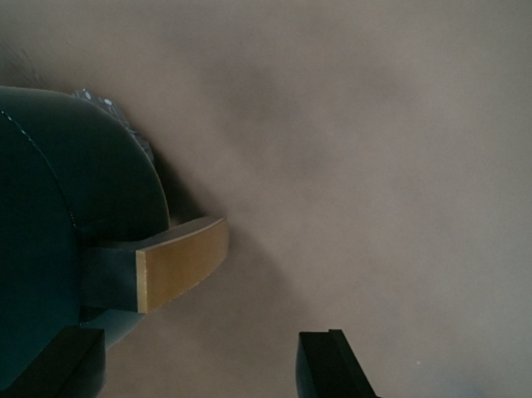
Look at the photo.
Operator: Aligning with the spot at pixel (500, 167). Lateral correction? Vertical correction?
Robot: right by 188 millimetres; up by 56 millimetres
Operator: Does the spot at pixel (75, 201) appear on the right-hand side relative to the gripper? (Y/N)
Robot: N
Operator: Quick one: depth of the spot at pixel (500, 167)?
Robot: approx. 302 millimetres
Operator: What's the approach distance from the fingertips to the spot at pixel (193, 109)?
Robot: approx. 205 millimetres
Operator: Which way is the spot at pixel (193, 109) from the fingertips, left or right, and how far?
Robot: left by 24 millimetres
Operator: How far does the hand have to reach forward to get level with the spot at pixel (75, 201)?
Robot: approx. 87 millimetres
